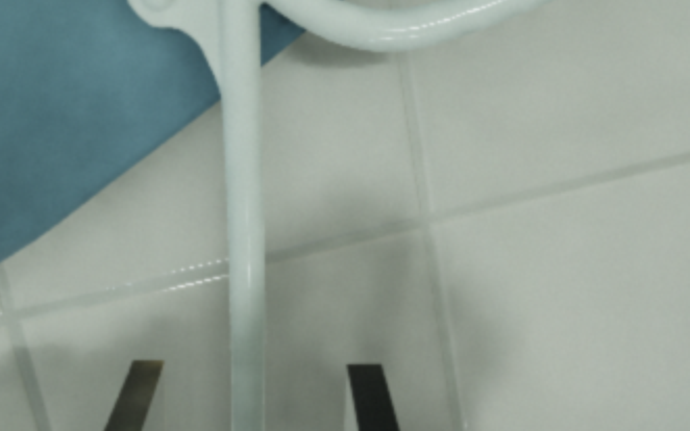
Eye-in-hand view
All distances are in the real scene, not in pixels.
How far is the spot at pixel [574, 396] located from the spot at pixel [563, 138]? Use a full sentence.
The estimated distance from the spot at pixel [563, 138] to the spot at pixel [574, 396] is 3.1 inches.
How far is the spot at pixel [113, 300] located from the spot at pixel [215, 42]? Use a full sentence.
The estimated distance from the spot at pixel [215, 42] to the spot at pixel [113, 300] is 3.5 inches.
How far is the spot at pixel [224, 65] located from the spot at pixel [30, 159]? Use a full sentence.
The estimated distance from the spot at pixel [30, 159] to the spot at pixel [224, 65] is 1.5 inches.
Please tell me the depth of the spot at pixel [224, 65] as seen from the camera. Use a full sentence.
The spot at pixel [224, 65] is at a depth of 4.6 inches.
Give the range difference of the spot at pixel [563, 138] relative to the spot at pixel [215, 42]. Use a full sentence.
The additional distance from the camera to the spot at pixel [563, 138], beyond the spot at pixel [215, 42], is 3.1 inches.
Can you see whether the spot at pixel [184, 1] or the spot at pixel [113, 300] is farther from the camera? Use a full sentence.
Seen from the camera, of the spot at pixel [184, 1] and the spot at pixel [113, 300] the further one is the spot at pixel [113, 300].
Compute the depth of the spot at pixel [30, 159] in camera coordinates. Use a full sentence.
The spot at pixel [30, 159] appears at a camera distance of 4.6 inches.
Work out how far the spot at pixel [574, 396] is from the camera's viewpoint. Use a full sentence.
Along the camera's viewing axis, the spot at pixel [574, 396] is 8.6 inches out.
